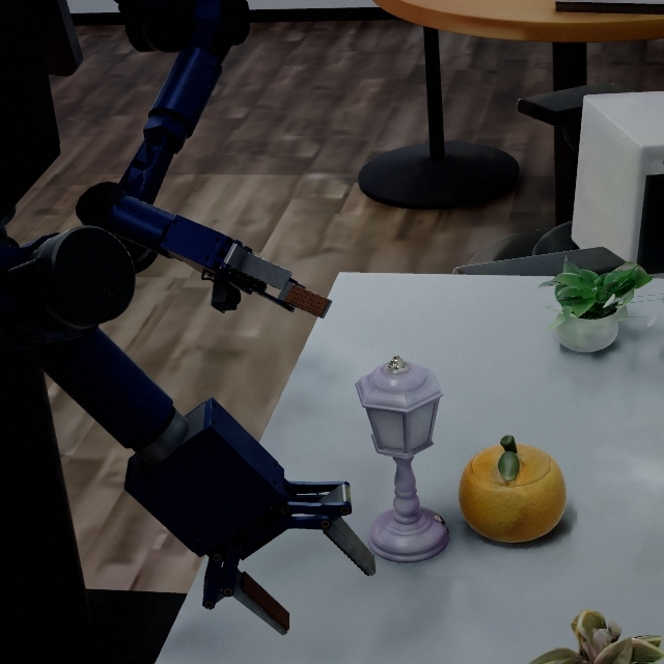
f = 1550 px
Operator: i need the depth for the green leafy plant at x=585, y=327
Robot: ~171 cm
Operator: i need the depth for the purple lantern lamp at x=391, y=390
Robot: ~134 cm
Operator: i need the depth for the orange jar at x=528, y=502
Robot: ~140 cm
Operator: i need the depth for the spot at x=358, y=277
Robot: ~195 cm
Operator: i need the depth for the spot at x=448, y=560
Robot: ~141 cm
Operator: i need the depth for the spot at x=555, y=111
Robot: ~266 cm
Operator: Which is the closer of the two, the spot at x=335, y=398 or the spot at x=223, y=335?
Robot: the spot at x=335, y=398
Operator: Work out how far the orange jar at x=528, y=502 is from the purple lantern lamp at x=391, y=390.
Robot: ~17 cm
